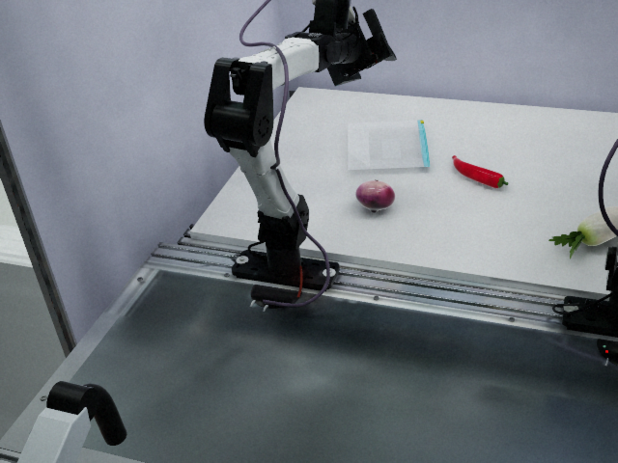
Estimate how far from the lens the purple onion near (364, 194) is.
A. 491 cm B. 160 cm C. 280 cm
B. 160 cm

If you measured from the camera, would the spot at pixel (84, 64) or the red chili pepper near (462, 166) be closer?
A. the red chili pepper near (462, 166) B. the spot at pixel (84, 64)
B. the spot at pixel (84, 64)

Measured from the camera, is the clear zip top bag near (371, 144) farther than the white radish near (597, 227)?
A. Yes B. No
A. Yes

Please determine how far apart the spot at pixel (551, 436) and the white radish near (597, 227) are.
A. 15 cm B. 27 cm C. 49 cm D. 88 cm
C. 49 cm

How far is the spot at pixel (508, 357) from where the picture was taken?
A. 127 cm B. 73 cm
A. 127 cm

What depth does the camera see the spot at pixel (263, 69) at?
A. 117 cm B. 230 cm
A. 117 cm

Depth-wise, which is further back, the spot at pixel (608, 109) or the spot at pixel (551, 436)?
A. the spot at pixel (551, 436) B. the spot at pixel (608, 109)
B. the spot at pixel (608, 109)

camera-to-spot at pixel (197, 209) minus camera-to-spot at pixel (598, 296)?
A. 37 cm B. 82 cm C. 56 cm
A. 37 cm

